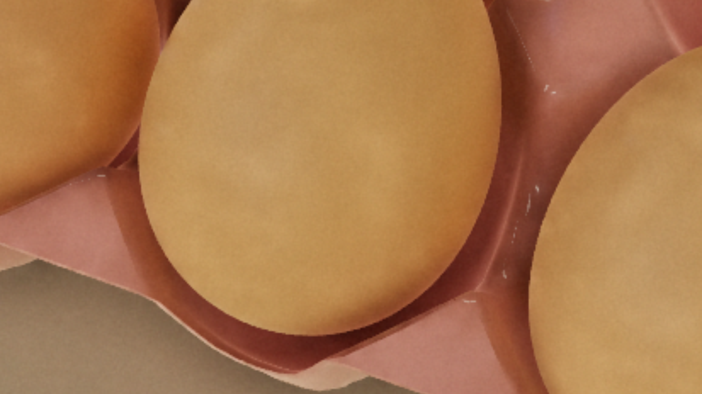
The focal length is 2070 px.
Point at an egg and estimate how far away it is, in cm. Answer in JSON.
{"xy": [356, 29], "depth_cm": 22.1}
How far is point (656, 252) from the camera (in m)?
0.214
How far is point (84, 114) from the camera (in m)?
0.237
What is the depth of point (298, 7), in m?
0.221
